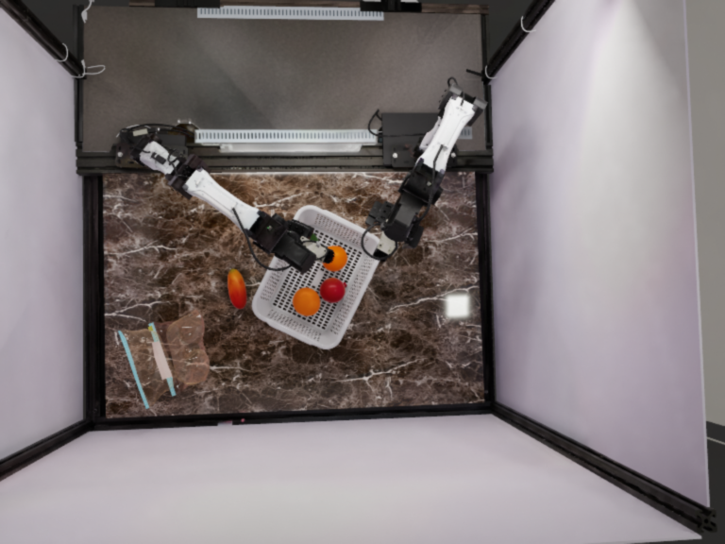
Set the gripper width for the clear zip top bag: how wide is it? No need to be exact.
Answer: approximately 19 cm
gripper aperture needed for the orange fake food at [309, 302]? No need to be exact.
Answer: approximately 8 cm
